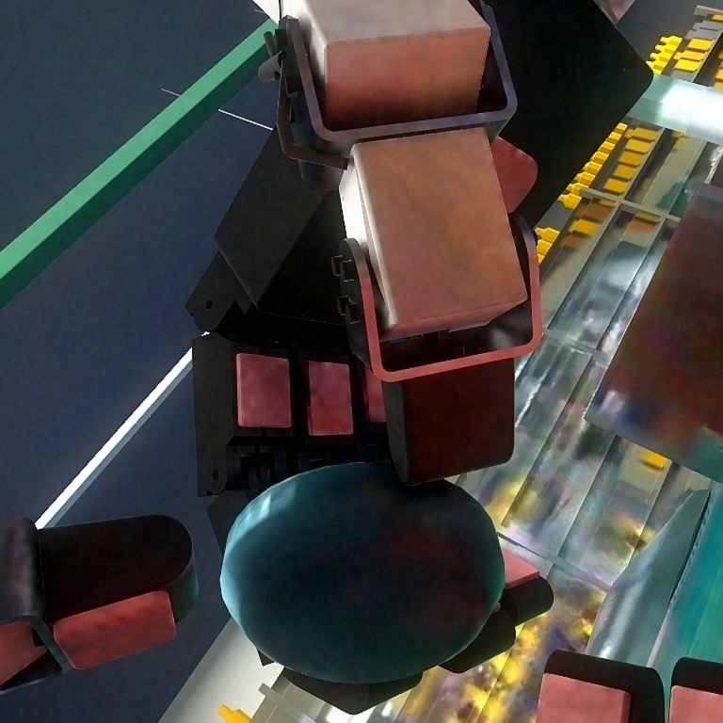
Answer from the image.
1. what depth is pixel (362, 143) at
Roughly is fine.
0.12 m.
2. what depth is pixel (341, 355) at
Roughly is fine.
0.27 m.
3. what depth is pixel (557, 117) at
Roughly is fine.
0.22 m.
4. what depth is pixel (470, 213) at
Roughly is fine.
0.12 m.
